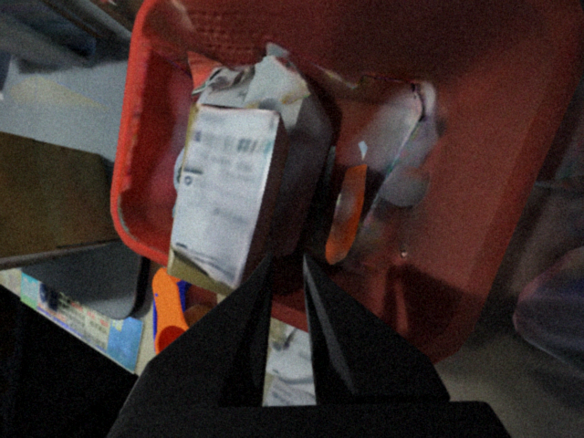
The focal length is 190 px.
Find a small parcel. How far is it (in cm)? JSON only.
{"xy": [212, 200], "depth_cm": 14.8}
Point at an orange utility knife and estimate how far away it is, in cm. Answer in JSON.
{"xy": [347, 199], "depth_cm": 24.0}
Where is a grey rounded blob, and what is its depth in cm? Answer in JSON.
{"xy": [416, 181], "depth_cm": 20.2}
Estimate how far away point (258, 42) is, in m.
0.21
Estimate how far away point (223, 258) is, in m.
0.15
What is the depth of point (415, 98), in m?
0.21
